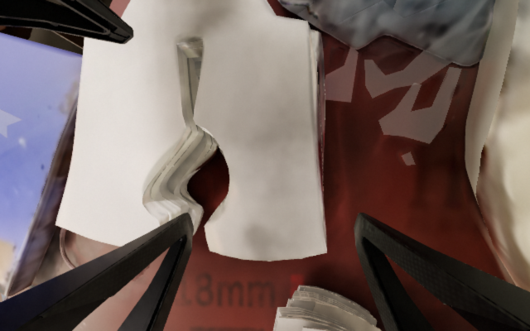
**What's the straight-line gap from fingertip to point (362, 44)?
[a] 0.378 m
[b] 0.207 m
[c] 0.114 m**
b

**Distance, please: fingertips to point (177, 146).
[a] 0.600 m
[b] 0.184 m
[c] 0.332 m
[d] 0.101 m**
d

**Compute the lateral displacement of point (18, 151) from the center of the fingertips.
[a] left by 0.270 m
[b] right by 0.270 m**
a

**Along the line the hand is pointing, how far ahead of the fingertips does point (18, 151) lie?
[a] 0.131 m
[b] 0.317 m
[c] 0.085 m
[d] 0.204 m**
c

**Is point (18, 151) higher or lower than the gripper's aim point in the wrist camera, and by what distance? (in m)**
Up by 0.008 m

